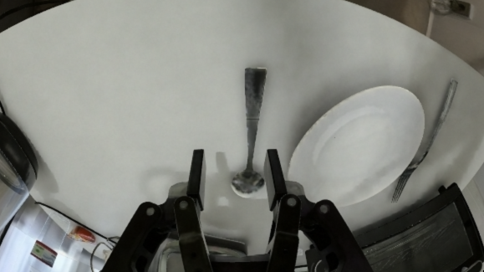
gripper axis vs the silver spoon at pixel x=256, y=82: inside 25 mm? Answer yes or no. No
Quick one: lateral offset from the jaws to the silver fork at pixel x=450, y=93? Right by 258 mm
What distance along the pointing axis separates the jaws from the silver spoon at pixel x=256, y=82? Approx. 39 mm
